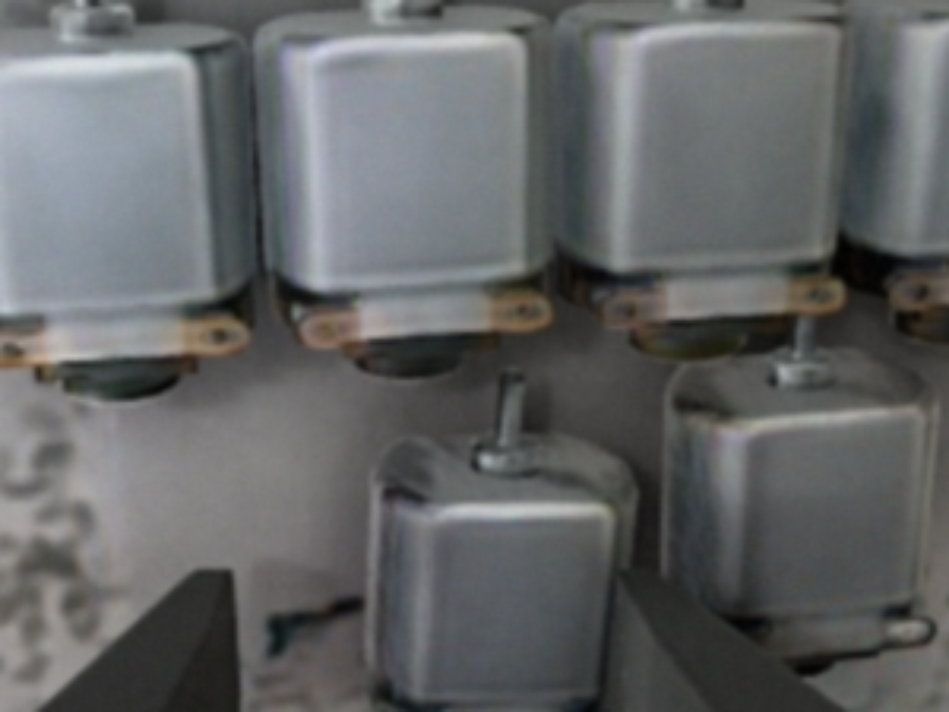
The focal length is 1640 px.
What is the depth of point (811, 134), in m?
0.10
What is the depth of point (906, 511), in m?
0.12
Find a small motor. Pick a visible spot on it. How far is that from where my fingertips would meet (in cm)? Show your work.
Where the fingertips would meet: at (421, 639), depth ≈ 12.1 cm
Small motor: at (495, 590), depth ≈ 11.4 cm
Ahead = object depth - fingertip depth = 11.4 - 12.1 = -0.7 cm
Right of the fingertips ≈ 0.5 cm
Down from the fingertips ≈ -0.4 cm
Straight-line distance = sqrt(ahead^2 + right^2 + down^2) = sqrt((-0.7)^2 + 0.5^2 + (-0.4)^2) = 0.9 cm
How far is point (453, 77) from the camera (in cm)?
9.9
